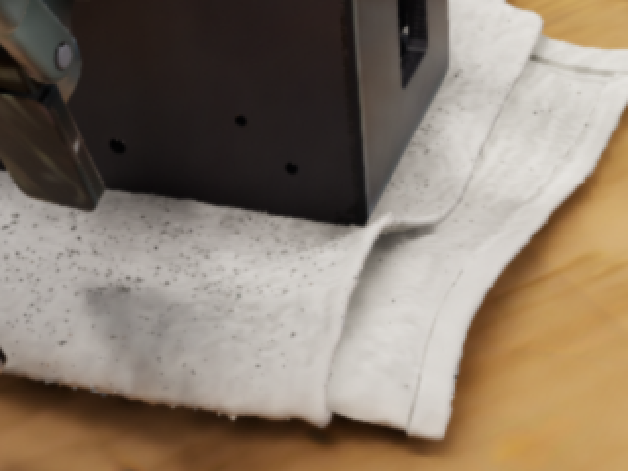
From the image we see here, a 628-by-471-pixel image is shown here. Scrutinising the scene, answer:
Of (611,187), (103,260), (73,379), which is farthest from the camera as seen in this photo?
(611,187)

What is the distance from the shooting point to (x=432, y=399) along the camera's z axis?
0.290 meters

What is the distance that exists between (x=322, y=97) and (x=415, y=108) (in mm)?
52

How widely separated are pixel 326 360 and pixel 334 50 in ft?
0.242

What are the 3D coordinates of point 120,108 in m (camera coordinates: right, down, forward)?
(-0.050, -0.033, 0.351)

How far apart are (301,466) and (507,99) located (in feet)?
0.477

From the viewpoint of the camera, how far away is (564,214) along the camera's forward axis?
1.181 ft

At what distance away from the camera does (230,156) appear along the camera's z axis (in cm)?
34.8

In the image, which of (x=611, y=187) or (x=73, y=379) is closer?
(x=73, y=379)

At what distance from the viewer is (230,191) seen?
1.163 feet

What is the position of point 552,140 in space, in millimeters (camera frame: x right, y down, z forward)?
(64, -26, 379)

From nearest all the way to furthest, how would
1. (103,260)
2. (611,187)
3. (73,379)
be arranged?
1. (73,379)
2. (103,260)
3. (611,187)

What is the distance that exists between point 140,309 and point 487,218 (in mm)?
92

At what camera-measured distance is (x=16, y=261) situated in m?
0.336

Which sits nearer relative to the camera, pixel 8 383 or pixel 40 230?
pixel 8 383

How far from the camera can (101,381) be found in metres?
0.303

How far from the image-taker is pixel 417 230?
349 mm

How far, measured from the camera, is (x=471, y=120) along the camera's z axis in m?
0.385

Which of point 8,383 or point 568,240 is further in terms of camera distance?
point 568,240

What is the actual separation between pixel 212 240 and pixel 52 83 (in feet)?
0.254

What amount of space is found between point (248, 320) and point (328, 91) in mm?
60

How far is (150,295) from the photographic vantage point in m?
0.317

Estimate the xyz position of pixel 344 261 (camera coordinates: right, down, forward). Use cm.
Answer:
(0.7, 0.6, 31.0)
